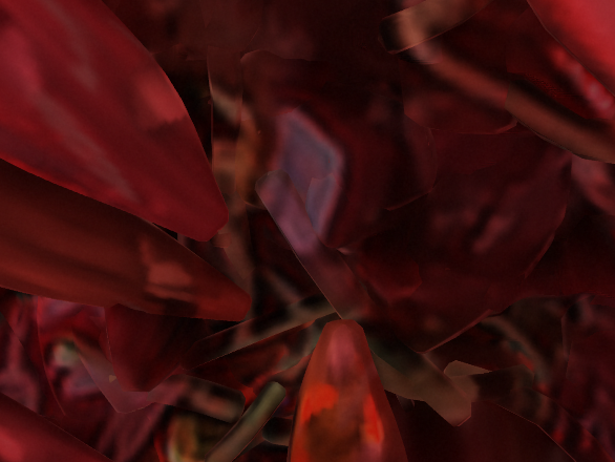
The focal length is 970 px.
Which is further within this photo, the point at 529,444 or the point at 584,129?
the point at 529,444

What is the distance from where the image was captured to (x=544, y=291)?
0.146 meters

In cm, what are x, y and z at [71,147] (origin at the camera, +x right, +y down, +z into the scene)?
(-2.9, -1.0, 11.9)

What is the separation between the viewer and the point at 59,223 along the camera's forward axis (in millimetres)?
133

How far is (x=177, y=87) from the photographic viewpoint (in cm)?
13.6

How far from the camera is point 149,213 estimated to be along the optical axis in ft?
0.412

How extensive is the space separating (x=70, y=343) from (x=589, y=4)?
0.102m

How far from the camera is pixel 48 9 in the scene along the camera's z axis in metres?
0.113

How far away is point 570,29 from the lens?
0.093 m

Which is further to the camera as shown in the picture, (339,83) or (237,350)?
(237,350)

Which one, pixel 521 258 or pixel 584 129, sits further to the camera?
pixel 521 258

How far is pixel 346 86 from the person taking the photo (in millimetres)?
125

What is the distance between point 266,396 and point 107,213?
3.9 cm

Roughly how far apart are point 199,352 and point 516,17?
6.9 centimetres

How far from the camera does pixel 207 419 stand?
0.527ft

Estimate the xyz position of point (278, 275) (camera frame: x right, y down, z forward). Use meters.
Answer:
(-0.004, 0.007, 0.145)

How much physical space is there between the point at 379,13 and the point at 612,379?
7.6cm

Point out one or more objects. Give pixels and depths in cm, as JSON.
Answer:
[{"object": "red chili", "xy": [58, 455], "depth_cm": 15.6}]
